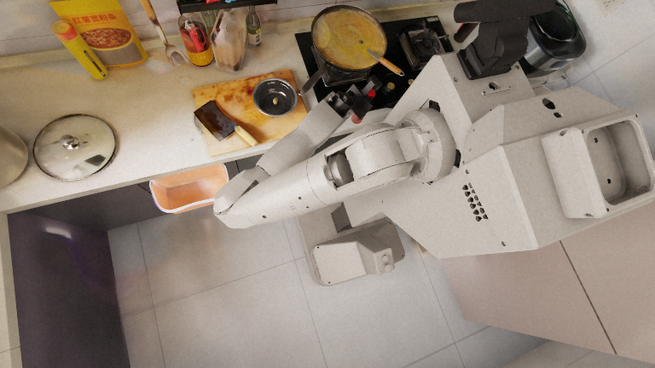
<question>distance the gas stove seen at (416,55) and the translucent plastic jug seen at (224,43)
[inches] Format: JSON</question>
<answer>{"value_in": 33.4}</answer>
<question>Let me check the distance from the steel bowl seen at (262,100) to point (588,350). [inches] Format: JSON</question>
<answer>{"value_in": 90.3}</answer>
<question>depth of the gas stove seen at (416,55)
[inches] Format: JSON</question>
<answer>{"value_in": 55.5}</answer>
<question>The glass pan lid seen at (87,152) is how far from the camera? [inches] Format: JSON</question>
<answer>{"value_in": 41.6}</answer>
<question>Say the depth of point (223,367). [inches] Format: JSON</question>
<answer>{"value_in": 64.5}</answer>
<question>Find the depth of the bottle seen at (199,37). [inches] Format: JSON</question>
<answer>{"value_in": 43.9}</answer>
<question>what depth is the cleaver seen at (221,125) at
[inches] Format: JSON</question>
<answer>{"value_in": 46.5}</answer>
